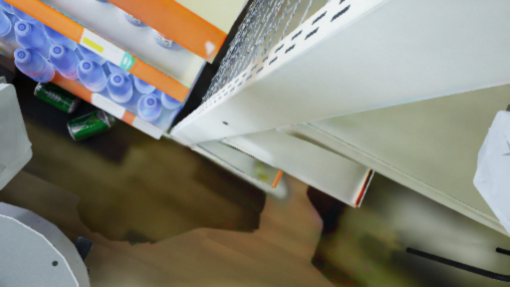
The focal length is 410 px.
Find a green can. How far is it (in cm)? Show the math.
Pixel: (89, 122)
Endpoints: (69, 131), (107, 118)
Size in pixels = √((107 − 69)² + (131 − 118)²) = 40 px
Real size ≈ 11.1 cm
Depth = focal length × real size / size in pixels = 410 × 11.1 / 40 = 113.8 cm
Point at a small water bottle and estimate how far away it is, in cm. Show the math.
Pixel: (96, 77)
Endpoints: (81, 80), (103, 69)
Size in pixels = √((103 − 81)² + (80 − 69)²) = 25 px
Real size ≈ 5.9 cm
Depth = focal length × real size / size in pixels = 410 × 5.9 / 25 = 96.8 cm
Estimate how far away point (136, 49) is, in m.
0.736
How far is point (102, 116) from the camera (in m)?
1.228
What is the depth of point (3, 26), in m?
1.063
